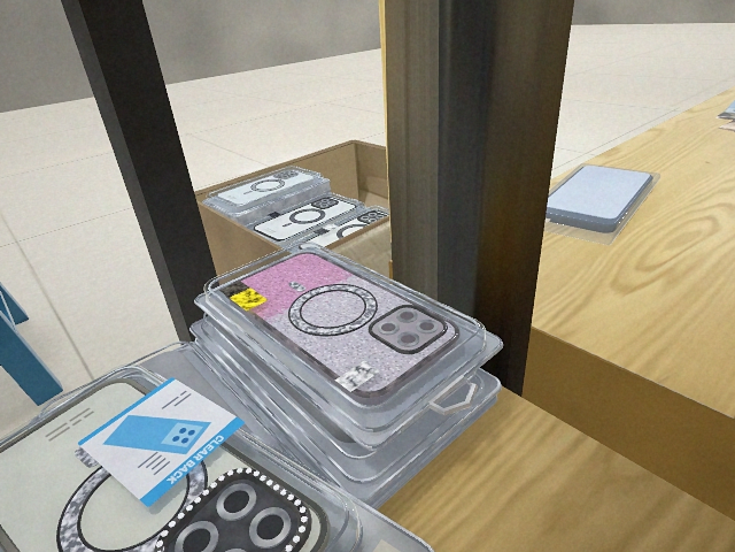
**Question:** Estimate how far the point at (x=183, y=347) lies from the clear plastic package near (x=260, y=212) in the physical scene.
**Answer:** Straight line: 42 centimeters.

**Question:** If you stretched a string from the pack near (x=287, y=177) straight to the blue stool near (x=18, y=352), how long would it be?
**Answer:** I'd say 45 centimeters.

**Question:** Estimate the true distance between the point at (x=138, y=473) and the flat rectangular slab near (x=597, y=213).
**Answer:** Roughly 43 centimeters.

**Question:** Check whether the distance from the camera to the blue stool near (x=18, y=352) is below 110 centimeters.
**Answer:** Yes

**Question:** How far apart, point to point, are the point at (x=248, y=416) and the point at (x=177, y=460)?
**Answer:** My estimate is 7 centimeters.

